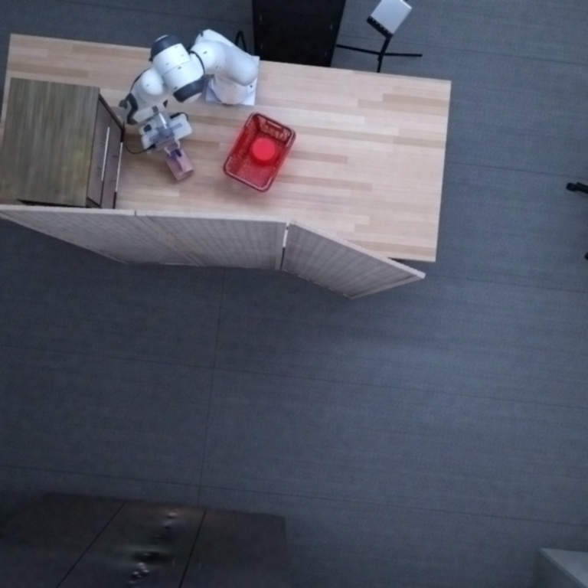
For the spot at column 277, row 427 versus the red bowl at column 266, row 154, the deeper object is the spot at column 277, row 427.
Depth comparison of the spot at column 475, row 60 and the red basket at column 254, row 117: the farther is the spot at column 475, row 60.
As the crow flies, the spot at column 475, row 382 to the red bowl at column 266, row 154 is 1.68 m.
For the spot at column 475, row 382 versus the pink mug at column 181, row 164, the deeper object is the spot at column 475, row 382.
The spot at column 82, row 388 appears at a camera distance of 3.74 m.
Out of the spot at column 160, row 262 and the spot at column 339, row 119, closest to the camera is the spot at column 339, row 119.
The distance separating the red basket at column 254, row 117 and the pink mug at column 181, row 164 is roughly 0.34 m.
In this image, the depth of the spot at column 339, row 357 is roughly 3.79 m.
